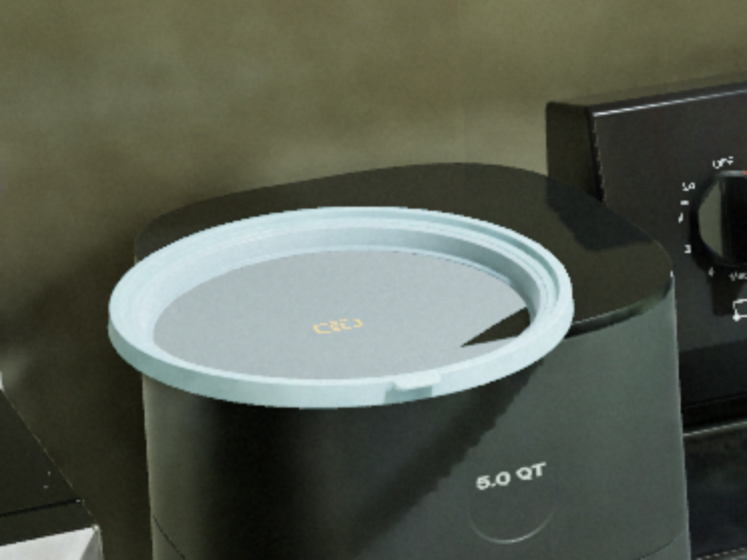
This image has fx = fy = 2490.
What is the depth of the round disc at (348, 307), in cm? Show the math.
Physical span ~ 22.2 cm
Edges: (108, 307), (572, 307)
Span in pixels = 572 - 108 = 464 px
Distance = focal length * physical span / span in pixels = 2490 * 22.2 / 464 = 119.1 cm
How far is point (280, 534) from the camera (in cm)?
119.4
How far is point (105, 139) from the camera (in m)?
1.377
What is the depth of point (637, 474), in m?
1.240
